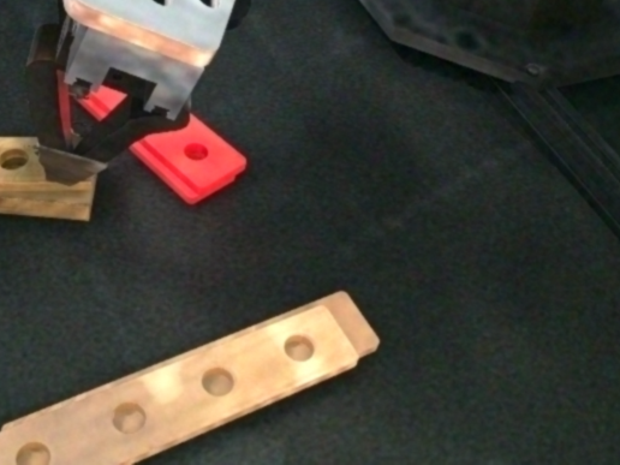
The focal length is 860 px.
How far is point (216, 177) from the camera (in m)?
0.40
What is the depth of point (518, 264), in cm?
40.4
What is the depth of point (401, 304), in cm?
37.8
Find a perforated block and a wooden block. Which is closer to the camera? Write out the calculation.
Perforated block: pixel (209, 174), depth ≈ 39.8 cm
Wooden block: pixel (264, 359), depth ≈ 33.5 cm
Comparison: 33.5 < 39.8
Answer: wooden block
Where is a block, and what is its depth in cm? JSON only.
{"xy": [141, 151], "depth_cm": 40.9}
